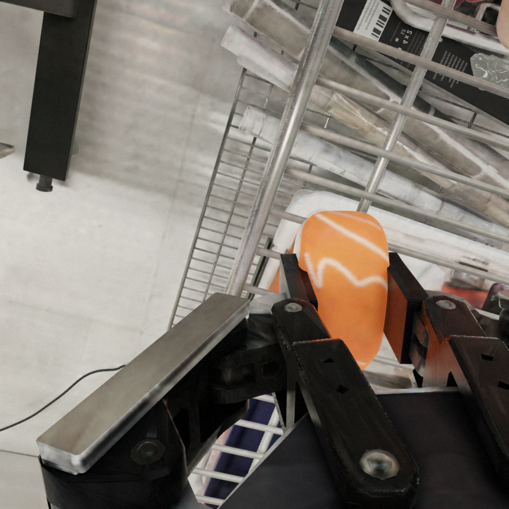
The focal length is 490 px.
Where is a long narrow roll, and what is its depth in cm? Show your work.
Location: (278, 71)
Edge pixels: (251, 71), (268, 46)
Size in pixels = √((268 - 251)² + (71 - 46)²) = 30 px
Real size ≈ 4.3 cm
Distance from the camera = focal length · real size / size in pixels = 490 · 4.3 / 30 = 70.2 cm
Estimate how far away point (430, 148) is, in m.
0.767
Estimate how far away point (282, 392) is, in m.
0.129
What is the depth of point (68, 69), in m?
0.780
